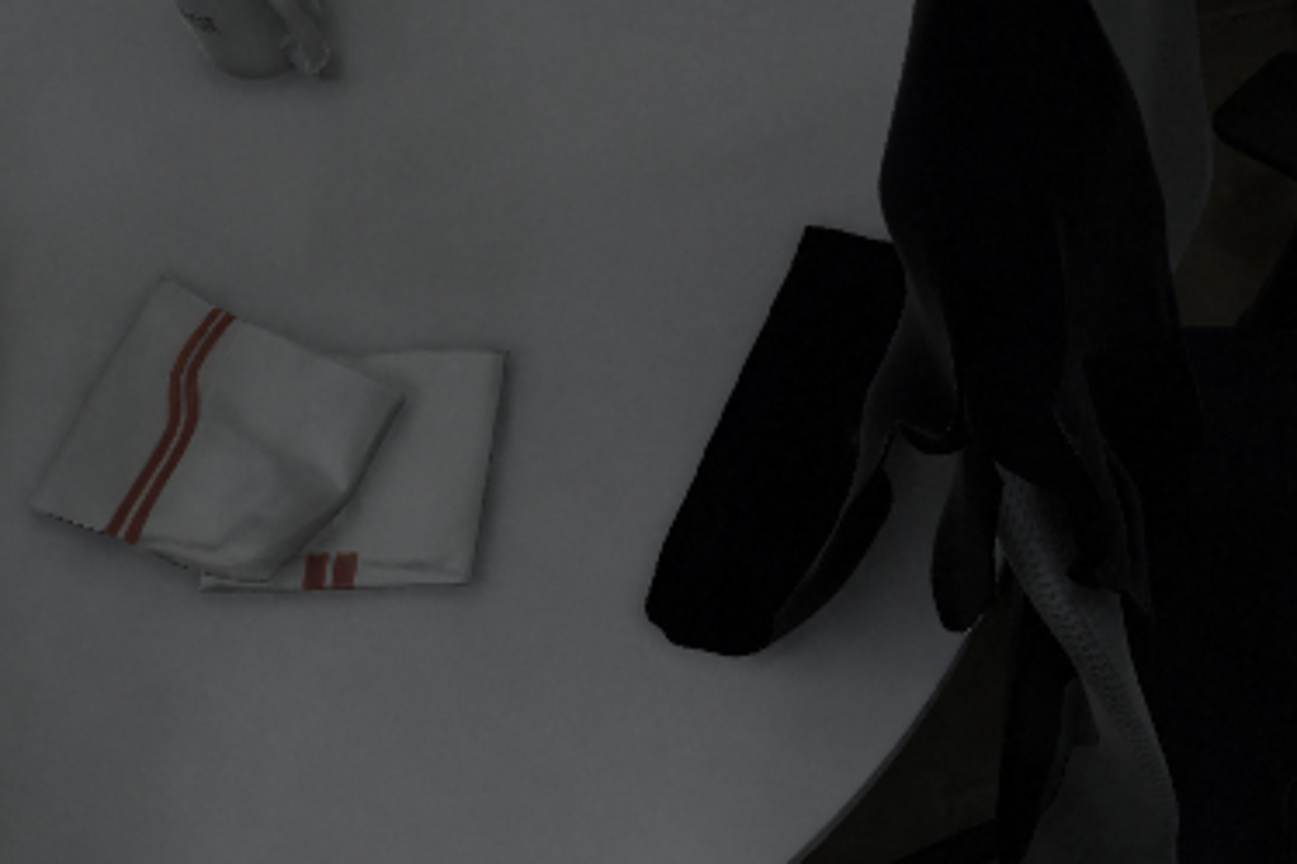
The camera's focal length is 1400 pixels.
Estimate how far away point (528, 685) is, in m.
0.739
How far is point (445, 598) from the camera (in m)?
0.763
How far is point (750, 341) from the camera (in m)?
0.822
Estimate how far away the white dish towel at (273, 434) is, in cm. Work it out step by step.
True span ≈ 14.5 cm
Opposite edges: (238, 593), (294, 340)
Apparent span = √((294 - 238)² + (593 - 340)²) = 259 px
Depth = focal length × true span / apparent span = 1400 × 14.5 / 259 = 78.4 cm
